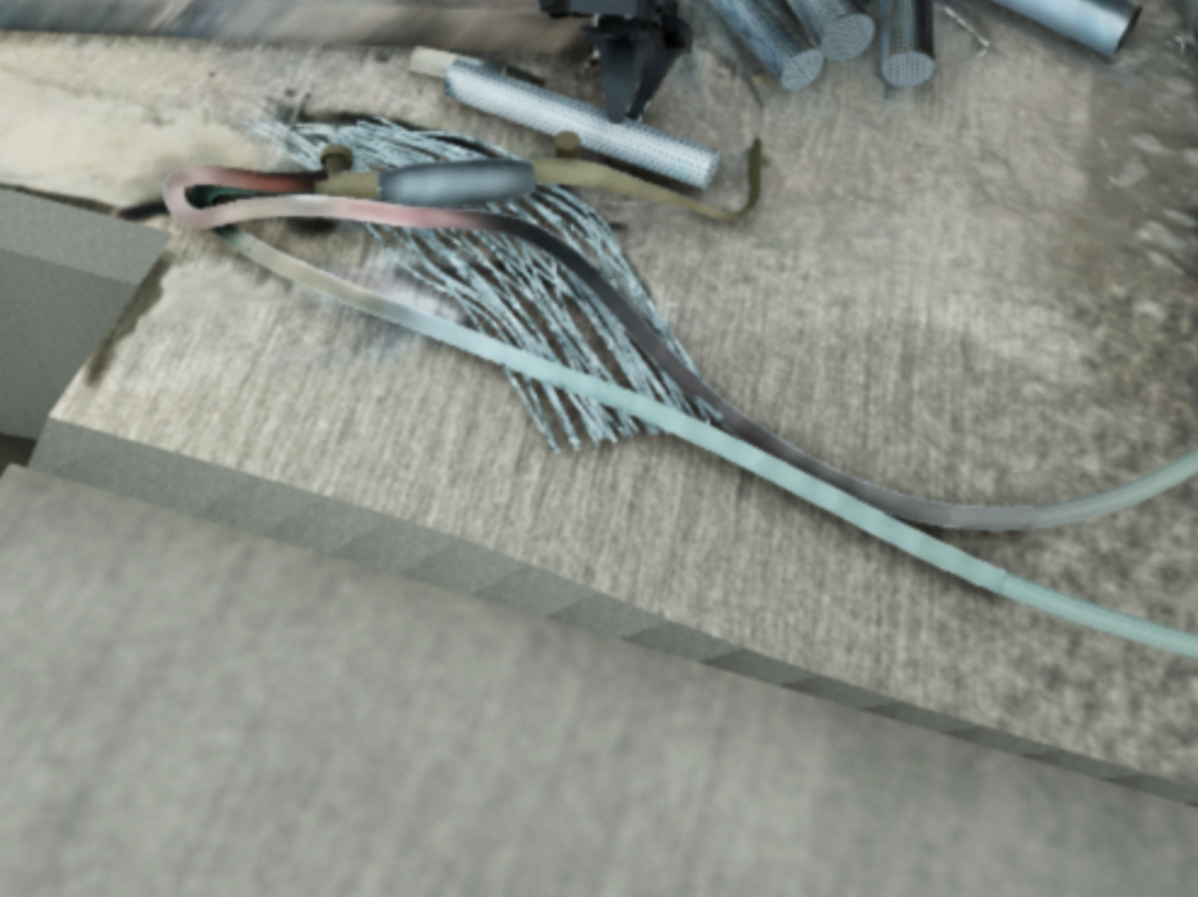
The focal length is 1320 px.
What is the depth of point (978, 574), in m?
0.852
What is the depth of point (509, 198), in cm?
101.3
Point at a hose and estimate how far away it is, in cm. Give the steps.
Position in the image: (326, 288)
Edges: (216, 226), (1003, 575)
Apparent size = √((1003 − 216)² + (575 − 226)²) = 861 px
Actual size ≈ 61.3 cm
Distance from the camera = focal length × actual size ÷ apparent size = 1320 × 61.3 ÷ 861 = 94.0 cm
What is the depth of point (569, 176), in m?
1.014
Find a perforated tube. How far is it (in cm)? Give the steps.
Position in the image: (620, 139)
Edges: (444, 75), (714, 170)
Apparent size = √((714 − 444)² + (170 − 75)²) = 286 px
Actual size ≈ 23.9 cm
Distance from the camera = focal length × actual size ÷ apparent size = 1320 × 23.9 ÷ 286 = 110.3 cm
